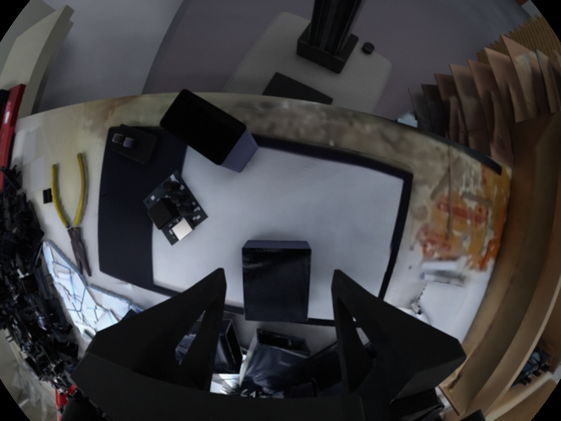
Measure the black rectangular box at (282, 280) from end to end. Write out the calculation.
Physical size ≈ 4.1 cm
Endpoints: (242, 280), (309, 280)
Size in the image = 309 - 242 = 67 px
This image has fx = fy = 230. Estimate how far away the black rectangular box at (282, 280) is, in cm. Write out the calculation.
Distance = focal length × physical size / size in the image = 230 × 4.1 / 67 = 14.1 cm
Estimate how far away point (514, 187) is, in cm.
14.8
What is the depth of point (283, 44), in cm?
60.4
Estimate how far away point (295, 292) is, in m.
0.134
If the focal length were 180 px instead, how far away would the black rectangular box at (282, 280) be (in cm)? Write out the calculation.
Distance = focal length × physical size / size in the image = 180 × 4.1 / 67 = 11.0 cm
